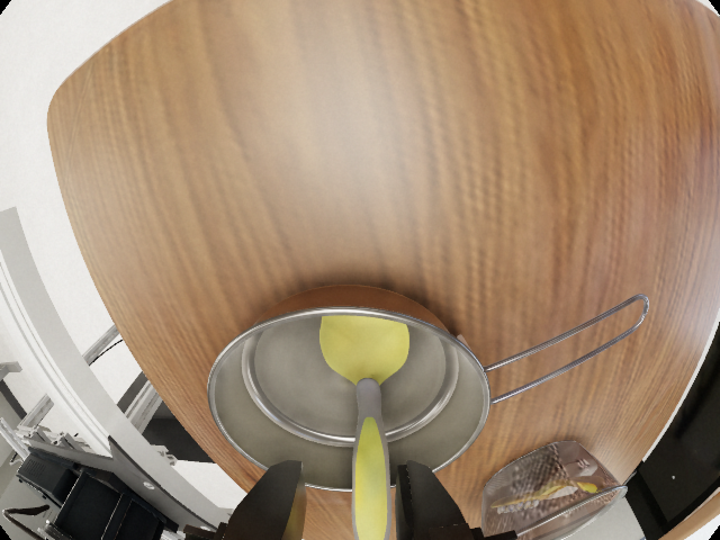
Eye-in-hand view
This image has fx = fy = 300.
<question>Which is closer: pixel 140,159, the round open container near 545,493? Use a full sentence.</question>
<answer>Of pixel 140,159 and the round open container near 545,493, nearest the camera position is pixel 140,159.</answer>
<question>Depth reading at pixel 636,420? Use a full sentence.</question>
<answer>Looking through the camera, pixel 636,420 is about 6.2 inches away.</answer>
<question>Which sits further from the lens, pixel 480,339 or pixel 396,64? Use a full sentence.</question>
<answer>From the camera's viewpoint, the farther of pixel 396,64 and pixel 480,339 is pixel 480,339.</answer>
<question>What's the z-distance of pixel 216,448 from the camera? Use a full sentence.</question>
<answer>Pixel 216,448 sits 5.9 inches from the camera.</answer>
